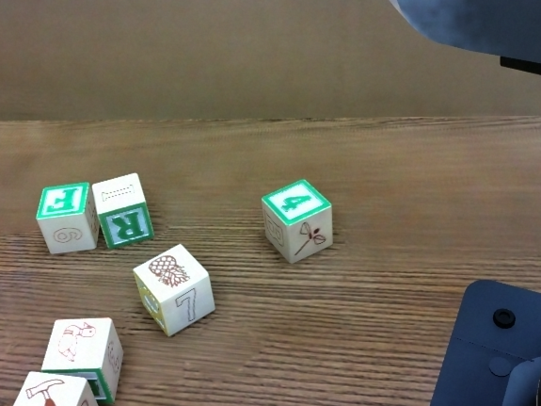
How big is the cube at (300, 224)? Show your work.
True size ≈ 4.2 cm
Edges: (283, 187), (314, 253)
Apparent size = √((314 - 283)² + (253 - 187)²) = 73 px
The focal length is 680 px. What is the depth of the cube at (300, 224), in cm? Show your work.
Depth = focal length · true size / apparent size = 680 · 4.2 / 73 = 39.1 cm
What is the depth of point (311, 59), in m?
0.475
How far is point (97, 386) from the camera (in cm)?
32.5
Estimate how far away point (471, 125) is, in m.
0.459
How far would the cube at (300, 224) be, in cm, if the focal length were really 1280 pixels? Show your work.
Depth = focal length · true size / apparent size = 1280 · 4.2 / 73 = 73.6 cm
